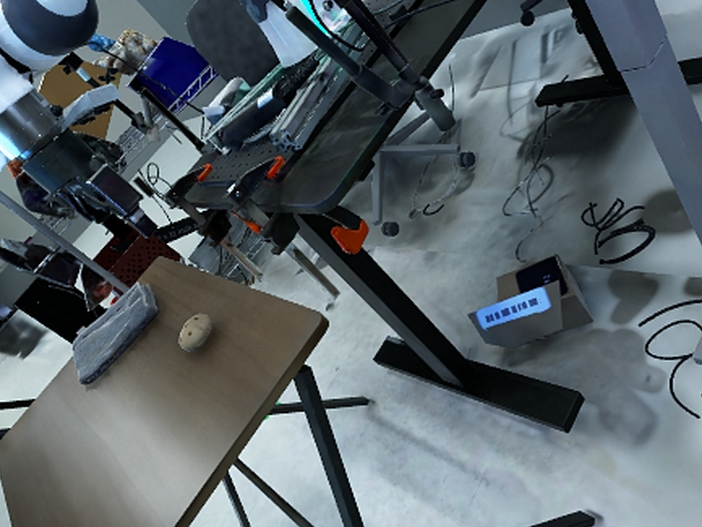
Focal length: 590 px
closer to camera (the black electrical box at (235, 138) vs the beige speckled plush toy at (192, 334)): beige speckled plush toy
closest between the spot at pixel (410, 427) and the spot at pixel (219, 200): spot at pixel (219, 200)
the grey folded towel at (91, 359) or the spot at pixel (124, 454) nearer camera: spot at pixel (124, 454)
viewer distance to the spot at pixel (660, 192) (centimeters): 143.5
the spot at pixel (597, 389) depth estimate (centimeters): 121.1
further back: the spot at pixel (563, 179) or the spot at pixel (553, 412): spot at pixel (563, 179)
